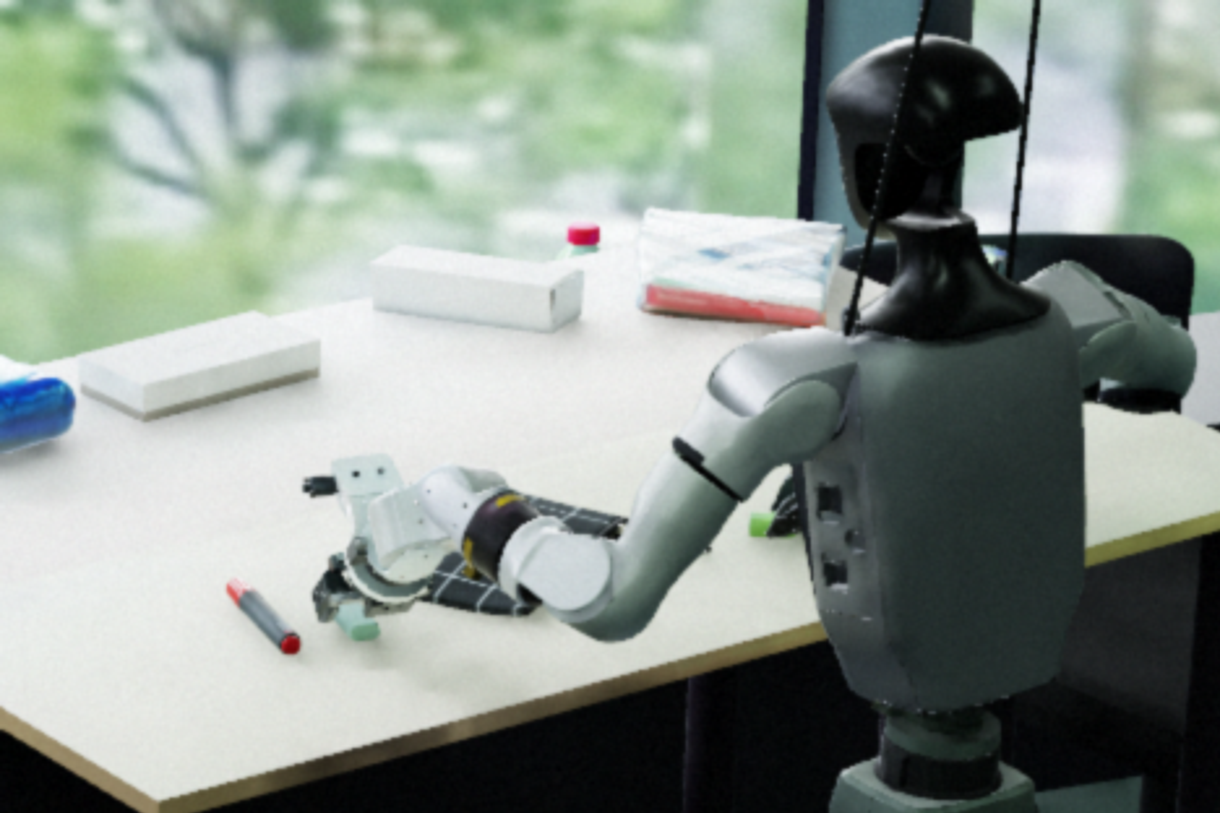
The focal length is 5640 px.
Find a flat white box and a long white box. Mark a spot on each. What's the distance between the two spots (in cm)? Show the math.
Flat white box: at (129, 381), depth ~ 466.0 cm
Long white box: at (535, 311), depth ~ 490.4 cm
Offset across the image ~ 33.1 cm
Depth offset = 490.4 - 466.0 = 24.4 cm
Straight-line distance = sqrt(offset across the image**2 + depth offset**2) = sqrt(33.1**2 + 24.4**2) = 41.1 cm
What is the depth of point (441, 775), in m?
5.480
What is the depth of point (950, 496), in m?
4.022
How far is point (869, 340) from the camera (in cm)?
400.7
